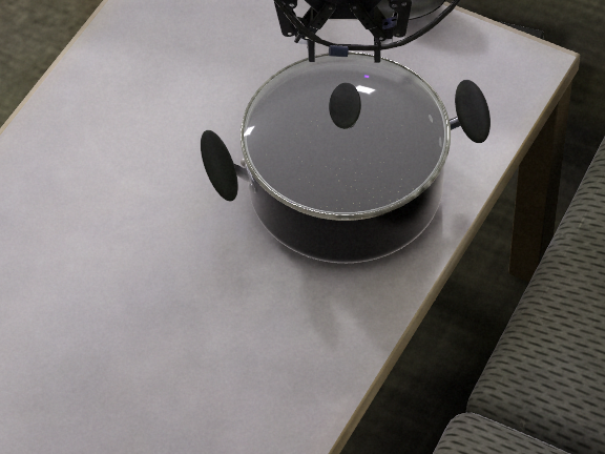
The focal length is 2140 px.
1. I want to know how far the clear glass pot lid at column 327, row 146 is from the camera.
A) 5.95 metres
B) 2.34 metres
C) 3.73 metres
B) 2.34 metres
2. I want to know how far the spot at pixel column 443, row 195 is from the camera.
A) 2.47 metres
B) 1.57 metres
A) 2.47 metres
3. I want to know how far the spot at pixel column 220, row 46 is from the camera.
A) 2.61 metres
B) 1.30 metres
A) 2.61 metres
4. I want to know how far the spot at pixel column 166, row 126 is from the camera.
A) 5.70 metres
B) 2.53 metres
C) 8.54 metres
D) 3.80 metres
B) 2.53 metres
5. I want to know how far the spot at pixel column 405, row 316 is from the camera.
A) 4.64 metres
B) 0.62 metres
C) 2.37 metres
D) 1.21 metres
C) 2.37 metres
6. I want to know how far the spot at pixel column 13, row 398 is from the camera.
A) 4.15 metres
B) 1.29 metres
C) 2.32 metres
C) 2.32 metres
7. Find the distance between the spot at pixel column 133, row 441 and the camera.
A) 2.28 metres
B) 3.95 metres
A) 2.28 metres
